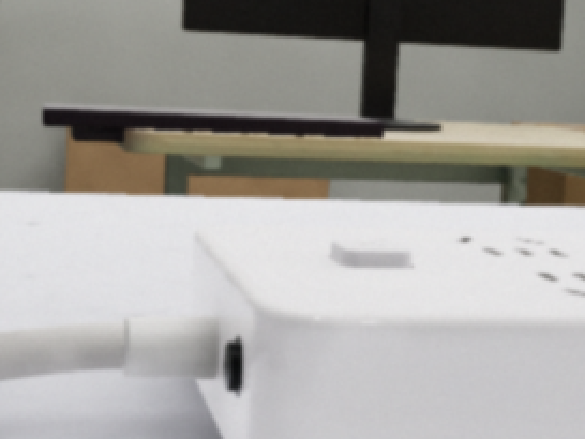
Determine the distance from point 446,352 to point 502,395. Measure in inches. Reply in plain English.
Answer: Looks like 0.4 inches.
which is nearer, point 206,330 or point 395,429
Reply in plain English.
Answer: Closer: point 395,429
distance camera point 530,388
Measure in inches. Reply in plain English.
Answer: Roughly 6.7 inches.
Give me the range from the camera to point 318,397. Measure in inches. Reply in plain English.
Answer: Around 6.5 inches.
